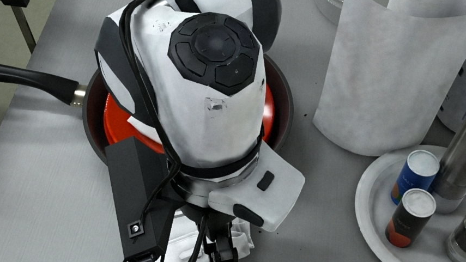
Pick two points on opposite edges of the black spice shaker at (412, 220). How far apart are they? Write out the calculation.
Actual span ≈ 4.0 cm
Edges: (396, 209), (423, 227)
Apparent span = √((423 − 396)² + (227 − 209)²) = 32 px
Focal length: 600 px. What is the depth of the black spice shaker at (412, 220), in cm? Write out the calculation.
Distance from the camera = focal length × actual span / apparent span = 600 × 4.0 / 32 = 75.0 cm
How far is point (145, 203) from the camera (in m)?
0.568
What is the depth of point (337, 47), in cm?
78.7
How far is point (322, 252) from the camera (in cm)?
80.8
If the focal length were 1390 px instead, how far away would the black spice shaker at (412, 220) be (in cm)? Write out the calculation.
Distance from the camera = focal length × actual span / apparent span = 1390 × 4.0 / 32 = 173.8 cm
